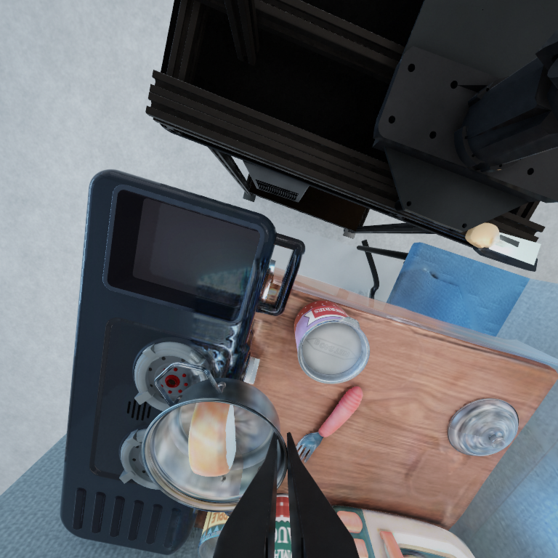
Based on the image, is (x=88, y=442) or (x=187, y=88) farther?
(x=88, y=442)

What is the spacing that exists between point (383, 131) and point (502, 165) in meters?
0.108

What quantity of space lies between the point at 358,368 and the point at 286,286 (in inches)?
4.10

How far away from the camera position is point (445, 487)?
0.999 ft

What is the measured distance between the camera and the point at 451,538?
0.995ft

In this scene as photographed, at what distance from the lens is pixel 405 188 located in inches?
8.47

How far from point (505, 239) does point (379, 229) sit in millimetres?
368

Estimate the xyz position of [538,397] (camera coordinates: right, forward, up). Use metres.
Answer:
(0.338, 0.270, -0.154)

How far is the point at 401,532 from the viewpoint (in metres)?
0.295

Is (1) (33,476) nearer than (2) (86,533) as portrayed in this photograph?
No

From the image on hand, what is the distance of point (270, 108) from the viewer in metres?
0.250

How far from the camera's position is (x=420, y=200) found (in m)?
0.218

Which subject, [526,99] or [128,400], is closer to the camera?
[526,99]

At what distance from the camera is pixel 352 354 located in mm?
202

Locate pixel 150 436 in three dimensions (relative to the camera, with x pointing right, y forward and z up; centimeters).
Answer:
(-8.8, 14.2, -10.7)

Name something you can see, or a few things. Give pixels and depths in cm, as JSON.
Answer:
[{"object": "utensil", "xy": [339, 412], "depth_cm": 25.9}, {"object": "silver pot lid", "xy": [492, 428], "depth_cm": 26.3}]

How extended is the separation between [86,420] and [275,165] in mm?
353

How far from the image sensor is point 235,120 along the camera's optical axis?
21.8 cm
